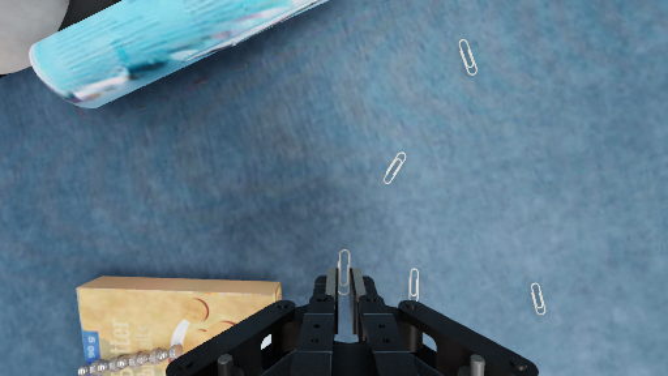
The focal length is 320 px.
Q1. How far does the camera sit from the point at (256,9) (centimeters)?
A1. I'd say 21.2 centimetres.

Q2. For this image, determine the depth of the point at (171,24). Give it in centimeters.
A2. It's roughly 20.6 centimetres from the lens.

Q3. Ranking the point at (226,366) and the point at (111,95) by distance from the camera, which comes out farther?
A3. The point at (111,95) is the farther one.

